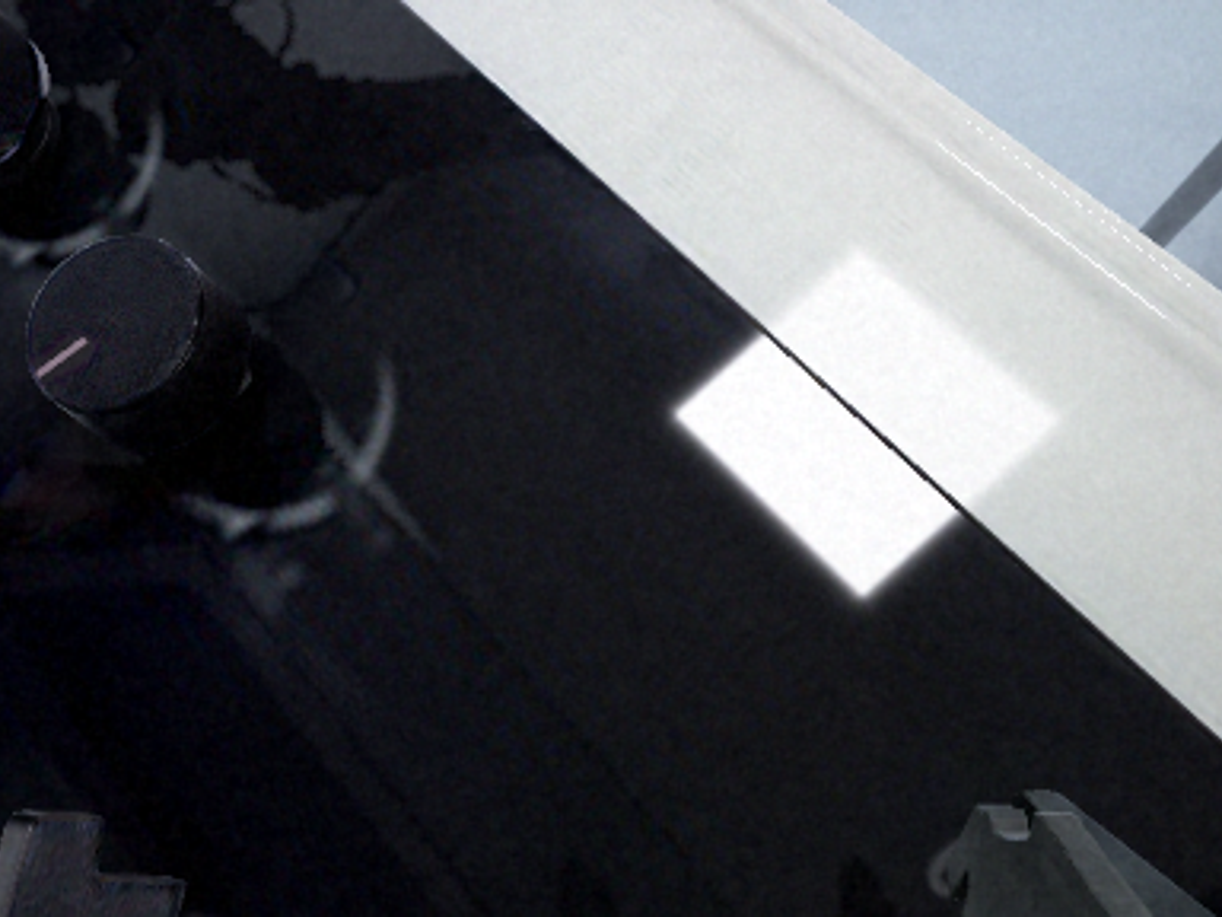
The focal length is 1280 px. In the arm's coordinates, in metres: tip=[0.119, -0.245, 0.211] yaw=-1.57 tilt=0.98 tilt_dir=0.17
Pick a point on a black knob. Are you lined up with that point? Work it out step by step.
Black knob: pixel (103, 326)
Spot straight below the gripper: (654, 864)
Gap right in the picture ≈ -0.098 m
Gap up in the picture ≈ 0.101 m
Picture right, in the arm's axes = (cos(yaw), sin(yaw)) = (cos(-1.57), sin(-1.57)) = (0.001, -1.000)
Picture up, in the arm's axes = (-sin(yaw), cos(yaw)) = (1.000, 0.001)
Move = gap right × picture right + gap up × picture up = -0.098 × (0.001, -1.000) + 0.101 × (1.000, 0.001) = (0.101, 0.098) m
Goal = tip + move = (0.119, -0.245) + (0.101, 0.098) = (0.220, -0.147) m
Length of the move = √(0.101² + 0.098²) = 0.141 m
Lined up (within 0.02 m)? 0.141 ≥ 0.02, so no
